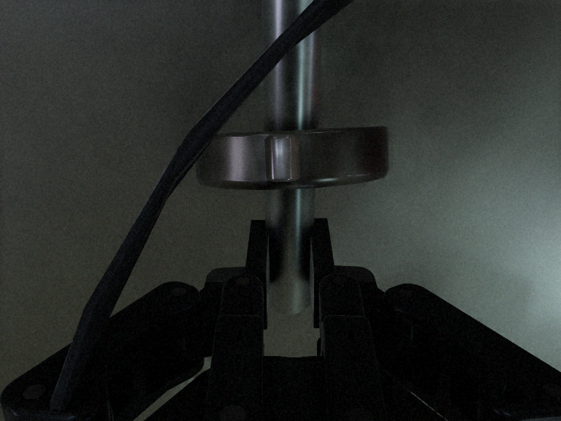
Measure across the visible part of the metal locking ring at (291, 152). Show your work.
Physical span: about 1.7 cm
Opposite edges: (290, 130), (293, 189)
Span in the image = sqrt((293 - 290)^2 + (189 - 130)^2) = 59 px
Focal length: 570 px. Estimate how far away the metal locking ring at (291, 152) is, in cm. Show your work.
Depth = focal length * physical span / span in the image = 570 * 1.7 / 59 = 16.4 cm
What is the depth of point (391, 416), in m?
0.125
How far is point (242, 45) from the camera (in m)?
0.269
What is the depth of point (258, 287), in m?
0.166
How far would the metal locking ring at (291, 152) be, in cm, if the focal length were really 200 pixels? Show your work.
Depth = focal length * physical span / span in the image = 200 * 1.7 / 59 = 5.8 cm
